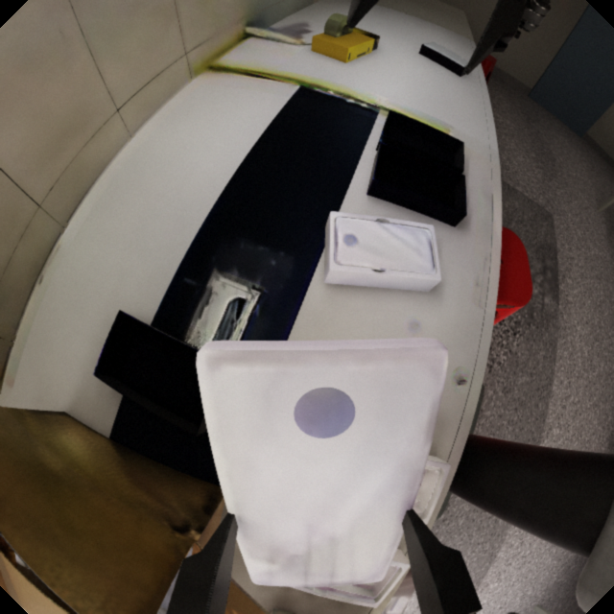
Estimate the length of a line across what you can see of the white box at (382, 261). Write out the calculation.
Physical size ≈ 10.7 cm
Endpoints: (380, 287), (386, 217)
Apparent size = √((386 − 380)² + (287 − 217)²) = 70 px
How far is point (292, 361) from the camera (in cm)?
7.8
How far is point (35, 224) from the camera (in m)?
0.336
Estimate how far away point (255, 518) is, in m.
0.092
